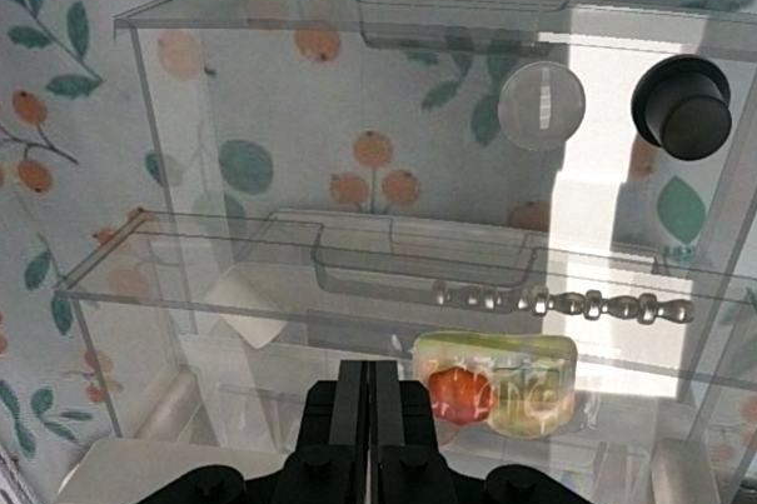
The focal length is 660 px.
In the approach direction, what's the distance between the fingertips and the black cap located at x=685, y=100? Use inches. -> 3.2 inches
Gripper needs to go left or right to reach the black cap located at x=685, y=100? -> Right
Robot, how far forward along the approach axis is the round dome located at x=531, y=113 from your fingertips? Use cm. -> 11.3 centimeters
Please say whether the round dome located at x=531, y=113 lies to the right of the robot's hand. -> Yes
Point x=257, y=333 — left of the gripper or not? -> Yes
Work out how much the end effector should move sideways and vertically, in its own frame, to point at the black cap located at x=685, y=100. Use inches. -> Right 3.8 inches, up 2.3 inches
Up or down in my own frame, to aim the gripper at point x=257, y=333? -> Down
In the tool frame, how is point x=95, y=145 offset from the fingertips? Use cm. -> Left 15.8 centimeters, up 1.4 centimeters, forward 25.2 centimeters
